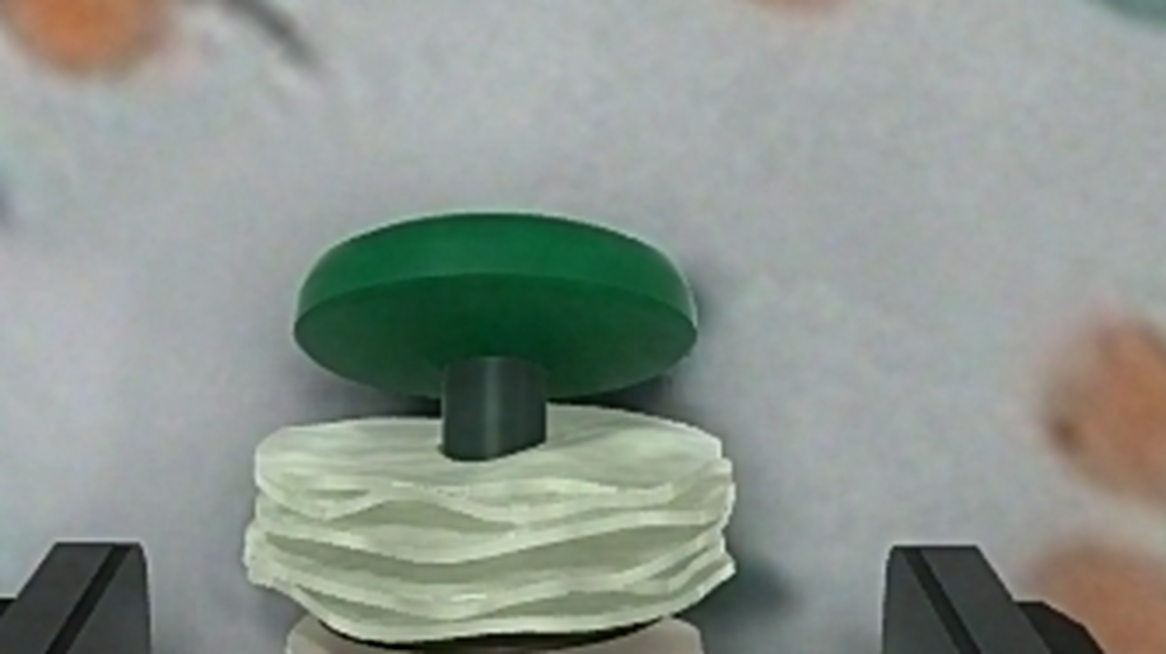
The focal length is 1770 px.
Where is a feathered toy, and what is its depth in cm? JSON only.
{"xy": [526, 575], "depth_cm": 13.9}
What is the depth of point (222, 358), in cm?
18.6
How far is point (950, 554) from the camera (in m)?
0.146
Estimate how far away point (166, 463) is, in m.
0.183
